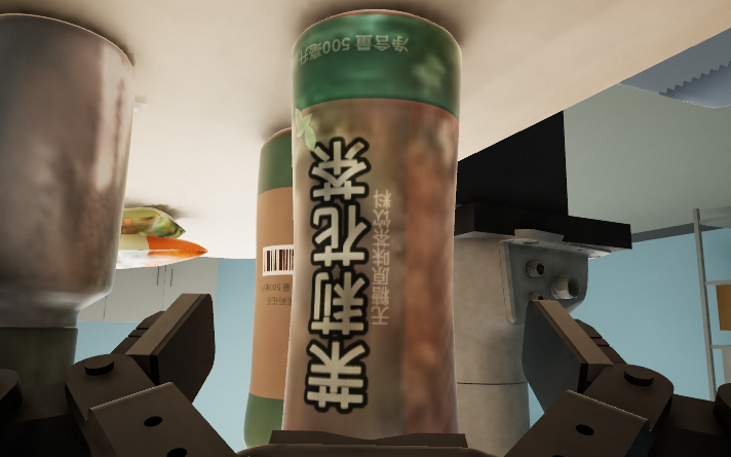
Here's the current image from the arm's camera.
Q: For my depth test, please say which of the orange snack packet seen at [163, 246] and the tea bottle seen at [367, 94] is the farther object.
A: the orange snack packet
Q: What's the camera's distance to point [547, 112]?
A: 266 mm
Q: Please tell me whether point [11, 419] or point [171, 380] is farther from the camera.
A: point [171, 380]
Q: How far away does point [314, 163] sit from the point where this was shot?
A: 174 mm
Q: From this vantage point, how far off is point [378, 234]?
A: 165 mm
